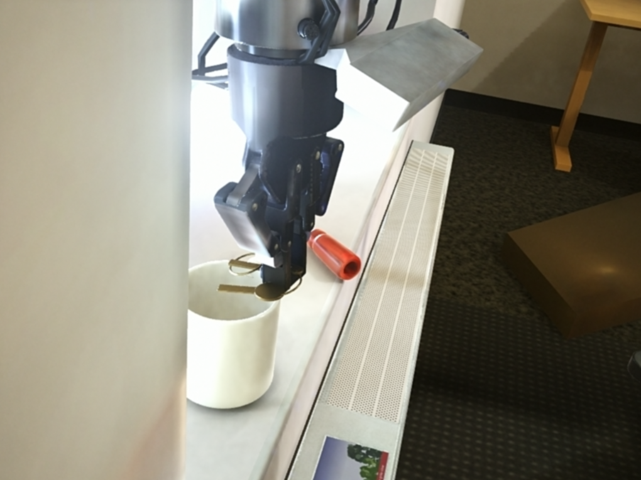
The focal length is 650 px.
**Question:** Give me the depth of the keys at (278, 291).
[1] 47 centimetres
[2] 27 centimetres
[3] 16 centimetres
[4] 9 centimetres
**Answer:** 1

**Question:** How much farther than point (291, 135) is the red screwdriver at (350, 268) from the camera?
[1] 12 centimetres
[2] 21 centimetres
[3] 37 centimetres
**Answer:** 3

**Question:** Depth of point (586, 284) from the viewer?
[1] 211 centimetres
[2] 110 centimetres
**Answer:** 1

